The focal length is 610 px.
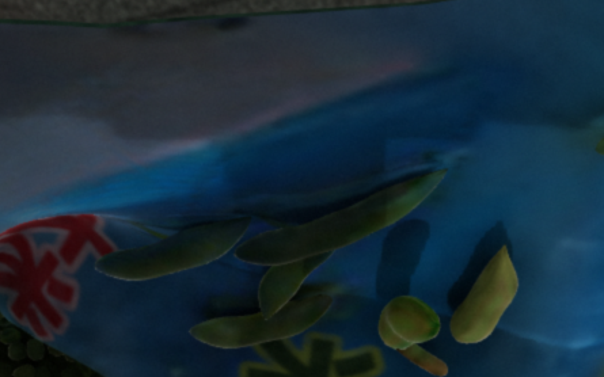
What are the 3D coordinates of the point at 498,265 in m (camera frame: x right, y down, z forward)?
(0.045, 0.018, 0.135)

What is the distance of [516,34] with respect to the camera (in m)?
0.105

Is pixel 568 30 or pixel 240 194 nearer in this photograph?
pixel 568 30

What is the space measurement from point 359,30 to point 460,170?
42mm

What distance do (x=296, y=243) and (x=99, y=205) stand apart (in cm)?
5.0

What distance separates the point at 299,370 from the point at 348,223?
0.244ft

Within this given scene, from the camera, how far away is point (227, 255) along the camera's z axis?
17.2 centimetres

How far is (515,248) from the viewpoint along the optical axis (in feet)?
0.465

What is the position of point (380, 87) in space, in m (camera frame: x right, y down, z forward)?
(0.015, -0.019, 0.116)

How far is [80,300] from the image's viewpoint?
0.215m

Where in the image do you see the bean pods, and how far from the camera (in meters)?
[359, 221], 0.137 meters

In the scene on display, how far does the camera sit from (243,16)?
108 millimetres

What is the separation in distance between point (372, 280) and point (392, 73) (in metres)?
0.067

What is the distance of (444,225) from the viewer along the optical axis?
0.471 feet

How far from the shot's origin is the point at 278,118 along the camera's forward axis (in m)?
0.125

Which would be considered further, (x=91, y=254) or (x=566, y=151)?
(x=91, y=254)

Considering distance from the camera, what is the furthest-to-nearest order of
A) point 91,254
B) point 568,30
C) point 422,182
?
point 91,254 → point 422,182 → point 568,30

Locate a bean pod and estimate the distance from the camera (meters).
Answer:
[409, 323], 0.136 meters

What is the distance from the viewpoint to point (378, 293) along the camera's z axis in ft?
0.540
